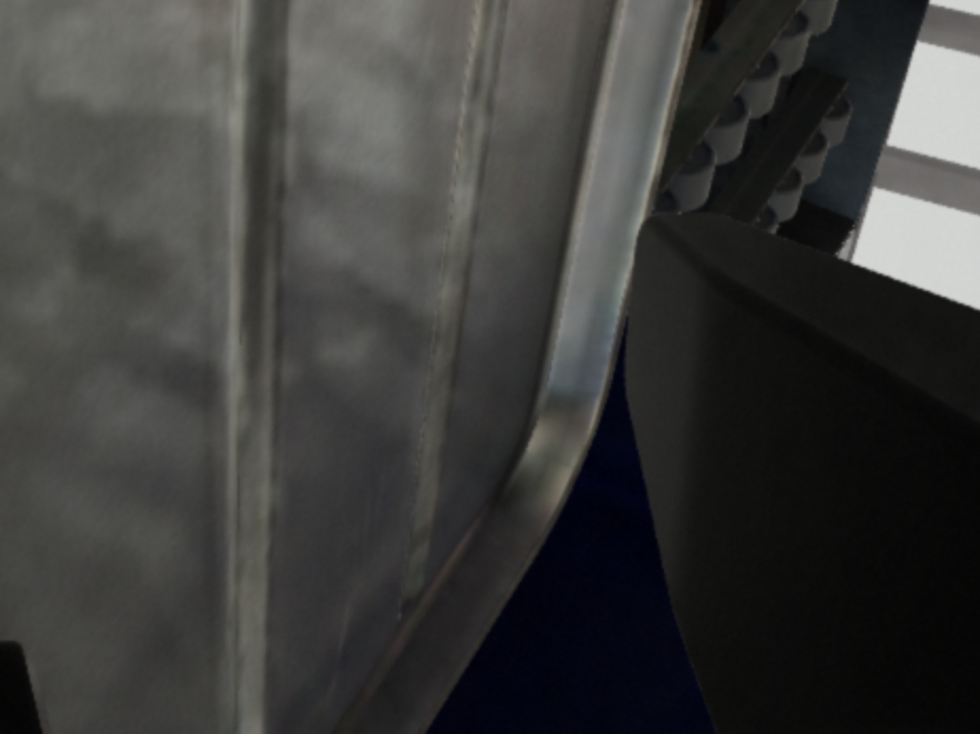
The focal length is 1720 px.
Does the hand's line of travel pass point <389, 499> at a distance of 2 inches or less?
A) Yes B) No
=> B) No
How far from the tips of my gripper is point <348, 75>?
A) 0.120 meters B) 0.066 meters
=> B) 0.066 meters
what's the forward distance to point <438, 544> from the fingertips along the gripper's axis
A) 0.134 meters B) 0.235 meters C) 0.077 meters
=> A) 0.134 meters
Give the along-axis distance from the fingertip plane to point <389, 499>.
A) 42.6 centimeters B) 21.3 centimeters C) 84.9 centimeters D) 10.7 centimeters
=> D) 10.7 centimeters
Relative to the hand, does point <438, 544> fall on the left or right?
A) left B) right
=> B) right
